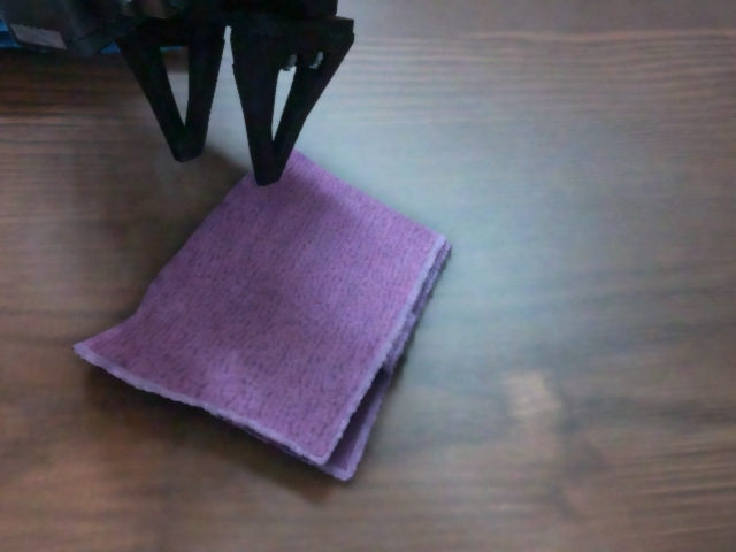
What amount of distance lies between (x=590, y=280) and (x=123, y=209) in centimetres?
25.2

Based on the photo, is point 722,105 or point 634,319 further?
point 722,105

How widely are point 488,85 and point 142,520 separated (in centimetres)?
31.3

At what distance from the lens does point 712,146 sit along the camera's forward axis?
0.390 meters

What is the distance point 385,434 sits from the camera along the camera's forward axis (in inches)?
11.43

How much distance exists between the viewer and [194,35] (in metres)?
0.317

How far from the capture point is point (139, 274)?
326 millimetres

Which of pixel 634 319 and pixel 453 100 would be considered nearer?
pixel 634 319

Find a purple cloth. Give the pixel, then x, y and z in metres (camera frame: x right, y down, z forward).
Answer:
(306, 330), at (-0.028, 0.025, 0.293)

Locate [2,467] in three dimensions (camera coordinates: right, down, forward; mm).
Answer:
(-157, 82, 275)

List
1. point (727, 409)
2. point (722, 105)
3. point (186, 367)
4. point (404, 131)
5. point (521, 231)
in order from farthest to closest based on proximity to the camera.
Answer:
point (722, 105), point (404, 131), point (521, 231), point (727, 409), point (186, 367)

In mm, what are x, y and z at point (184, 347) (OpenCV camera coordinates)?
(-82, 32, 285)

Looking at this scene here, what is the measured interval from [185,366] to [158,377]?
12 millimetres

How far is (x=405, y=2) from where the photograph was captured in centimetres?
44.4

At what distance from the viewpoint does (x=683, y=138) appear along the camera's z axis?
1.285 feet

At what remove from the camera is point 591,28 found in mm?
440

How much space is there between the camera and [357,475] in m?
0.280

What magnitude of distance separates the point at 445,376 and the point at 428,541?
0.244 ft
